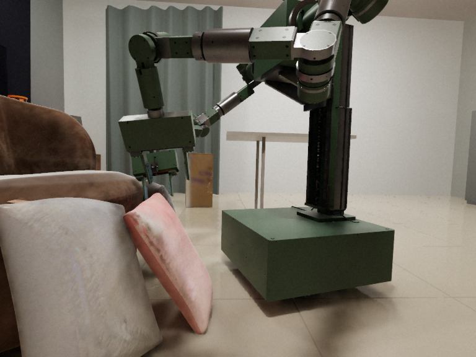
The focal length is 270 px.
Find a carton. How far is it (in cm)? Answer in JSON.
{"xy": [202, 181], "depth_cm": 269.9}
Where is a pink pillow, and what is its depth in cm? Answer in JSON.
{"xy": [178, 266], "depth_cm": 74.4}
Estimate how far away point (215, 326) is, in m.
0.774
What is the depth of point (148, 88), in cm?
54.3
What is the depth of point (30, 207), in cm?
53.5
